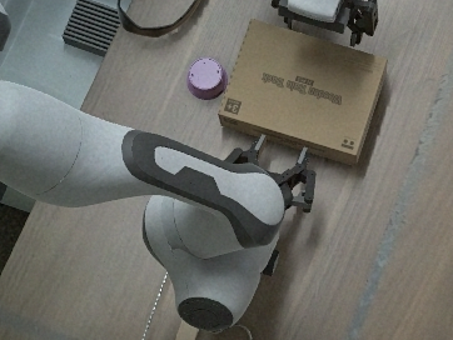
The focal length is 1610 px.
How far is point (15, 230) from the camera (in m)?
3.113
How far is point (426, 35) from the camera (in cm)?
229.7
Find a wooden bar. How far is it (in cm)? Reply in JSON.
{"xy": [189, 331], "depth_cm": 217.8}
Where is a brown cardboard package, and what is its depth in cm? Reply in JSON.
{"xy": [330, 83], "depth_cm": 221.8}
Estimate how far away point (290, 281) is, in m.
2.212
